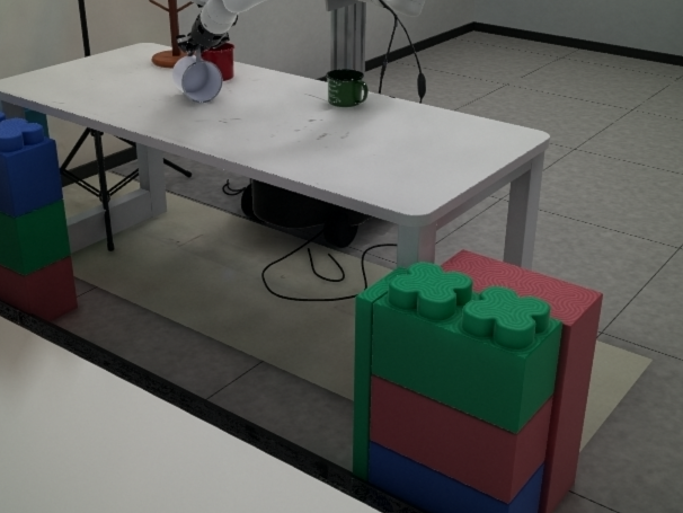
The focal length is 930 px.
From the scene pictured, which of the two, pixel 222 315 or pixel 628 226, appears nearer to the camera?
pixel 222 315

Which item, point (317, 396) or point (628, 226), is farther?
point (628, 226)

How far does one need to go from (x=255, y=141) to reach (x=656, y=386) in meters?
1.129

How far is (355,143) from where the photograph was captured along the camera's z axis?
2.102 meters

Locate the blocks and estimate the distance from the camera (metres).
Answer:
(453, 401), 1.647 metres

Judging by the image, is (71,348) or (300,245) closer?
(71,348)

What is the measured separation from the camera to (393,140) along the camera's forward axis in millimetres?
2124

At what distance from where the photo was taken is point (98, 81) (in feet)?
8.240

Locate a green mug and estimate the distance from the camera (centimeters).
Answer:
(351,82), 229.9 centimeters

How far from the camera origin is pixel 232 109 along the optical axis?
7.573 ft

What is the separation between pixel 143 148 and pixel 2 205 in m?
0.720

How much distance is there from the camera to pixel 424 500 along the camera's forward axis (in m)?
1.786

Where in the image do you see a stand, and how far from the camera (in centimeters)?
[105, 198], 290.9 centimeters

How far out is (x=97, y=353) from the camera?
2.314m

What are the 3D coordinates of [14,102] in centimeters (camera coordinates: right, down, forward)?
(-85.2, -40.2, 240.5)

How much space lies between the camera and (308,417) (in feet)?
6.996

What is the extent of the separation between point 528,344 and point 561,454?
1.202 ft

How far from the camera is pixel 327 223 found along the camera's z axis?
2841mm

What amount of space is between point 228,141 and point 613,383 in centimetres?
109.2

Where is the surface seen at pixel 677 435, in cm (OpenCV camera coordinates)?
(75.3, 40.1, 208.7)

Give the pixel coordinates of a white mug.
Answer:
(204, 80)

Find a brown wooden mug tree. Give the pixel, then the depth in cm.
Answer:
(170, 56), 267.3 cm
